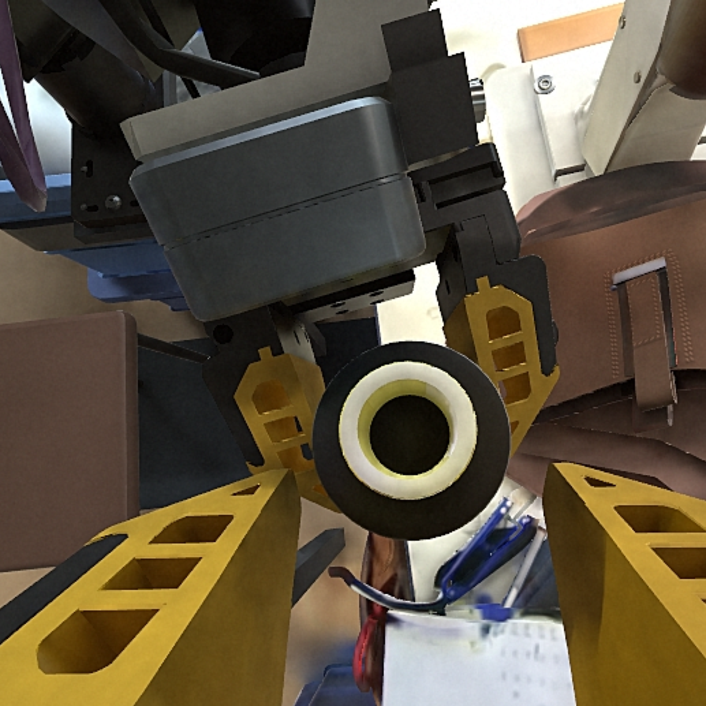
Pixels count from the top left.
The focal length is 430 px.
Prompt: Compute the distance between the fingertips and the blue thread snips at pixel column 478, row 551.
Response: 8.8 inches.

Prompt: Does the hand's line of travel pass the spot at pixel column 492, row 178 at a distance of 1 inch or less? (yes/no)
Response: No.

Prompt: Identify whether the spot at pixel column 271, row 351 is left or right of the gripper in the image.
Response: Left.

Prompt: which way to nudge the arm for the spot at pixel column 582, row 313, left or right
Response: Right.

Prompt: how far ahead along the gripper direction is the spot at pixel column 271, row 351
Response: 1.6 inches.

